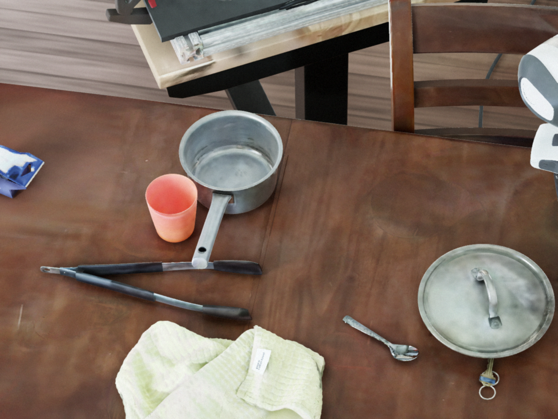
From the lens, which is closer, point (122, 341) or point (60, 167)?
point (122, 341)

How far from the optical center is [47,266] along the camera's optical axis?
2.804 meters

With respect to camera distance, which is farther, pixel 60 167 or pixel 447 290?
pixel 60 167

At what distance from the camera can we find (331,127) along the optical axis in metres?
2.950

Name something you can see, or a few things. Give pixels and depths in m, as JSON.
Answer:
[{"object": "steel pot lid", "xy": [493, 293], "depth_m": 2.652}, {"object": "spoon", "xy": [413, 352], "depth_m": 2.678}, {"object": "orange cup", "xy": [173, 222], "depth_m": 2.765}]

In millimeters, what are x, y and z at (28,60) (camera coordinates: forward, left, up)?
(4078, 537, 320)

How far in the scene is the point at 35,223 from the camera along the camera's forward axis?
285.3cm

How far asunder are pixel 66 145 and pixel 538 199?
2.394 ft

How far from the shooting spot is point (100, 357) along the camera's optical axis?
2.703 meters

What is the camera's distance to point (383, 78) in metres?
4.020

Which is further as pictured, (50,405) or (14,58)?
(14,58)

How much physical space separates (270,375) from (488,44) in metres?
0.640

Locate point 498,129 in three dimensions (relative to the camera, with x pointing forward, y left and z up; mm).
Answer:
(2987, -344, 126)

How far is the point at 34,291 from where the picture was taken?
9.111 feet

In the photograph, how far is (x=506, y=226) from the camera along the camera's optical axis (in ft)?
9.264

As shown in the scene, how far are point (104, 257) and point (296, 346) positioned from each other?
35.0 cm

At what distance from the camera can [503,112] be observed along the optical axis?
3.954m

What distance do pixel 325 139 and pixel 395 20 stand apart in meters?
0.221
